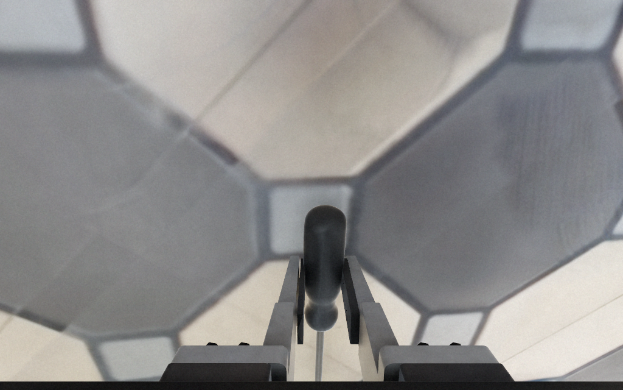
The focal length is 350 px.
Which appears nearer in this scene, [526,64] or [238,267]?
[526,64]

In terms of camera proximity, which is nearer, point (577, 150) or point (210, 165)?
point (210, 165)

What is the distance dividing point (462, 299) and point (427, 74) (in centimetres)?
15.7

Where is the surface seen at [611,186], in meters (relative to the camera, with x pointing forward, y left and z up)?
(0.197, -0.171, 0.005)

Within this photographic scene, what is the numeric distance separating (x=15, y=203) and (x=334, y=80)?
0.498 feet

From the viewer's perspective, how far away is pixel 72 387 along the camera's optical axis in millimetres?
68

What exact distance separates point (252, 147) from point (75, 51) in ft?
0.240

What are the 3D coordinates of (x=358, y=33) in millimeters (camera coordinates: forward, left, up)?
(136, -19, 64)

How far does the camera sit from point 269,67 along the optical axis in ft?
0.455

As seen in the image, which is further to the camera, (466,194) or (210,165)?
(466,194)

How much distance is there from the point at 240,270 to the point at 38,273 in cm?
10.1

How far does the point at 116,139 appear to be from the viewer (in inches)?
5.74

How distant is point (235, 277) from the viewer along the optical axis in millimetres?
195

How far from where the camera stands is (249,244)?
7.26 inches

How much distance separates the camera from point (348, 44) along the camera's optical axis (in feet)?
0.453

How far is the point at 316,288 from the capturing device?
154 millimetres

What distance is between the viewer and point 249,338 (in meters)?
0.225
